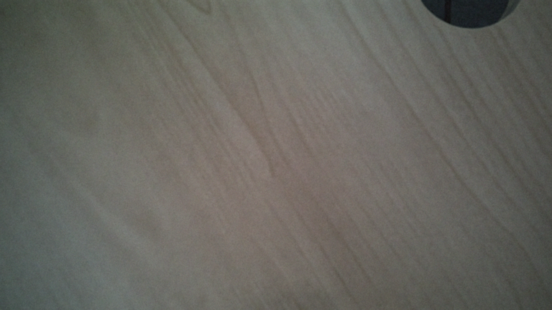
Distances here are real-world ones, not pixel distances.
For the log: distance between the spot at pixel (462,87) and the spot at pixel (252,94)?
The spot at pixel (462,87) and the spot at pixel (252,94) are 3.4 inches apart.
Camera-to-spot at pixel (462,87) range?
From the lens, the spot at pixel (462,87) is about 9.9 inches away.
Please report the distance between the lens and the spot at pixel (88,275).
Along the camera's viewing axis, the spot at pixel (88,275) is 9.4 inches out.
Range to the spot at pixel (522,179)?
The camera sees the spot at pixel (522,179) at a depth of 9.8 inches.
Tell me how far into the scene the spot at pixel (8,188) sits, measured from the camera.
The distance from the camera to the spot at pixel (8,188) comes out to 9.4 inches.
